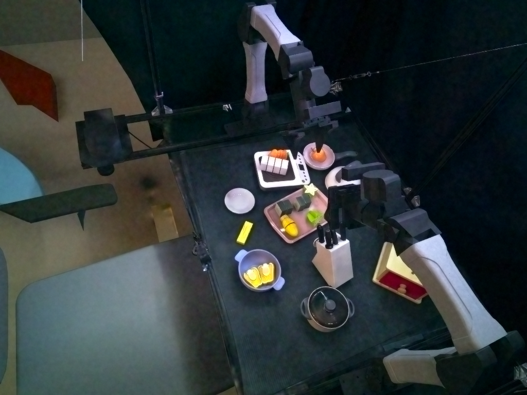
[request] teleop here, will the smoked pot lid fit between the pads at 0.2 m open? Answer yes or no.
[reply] Yes
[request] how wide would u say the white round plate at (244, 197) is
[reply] 0.100 m
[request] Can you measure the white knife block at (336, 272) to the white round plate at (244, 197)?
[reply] 0.389 m
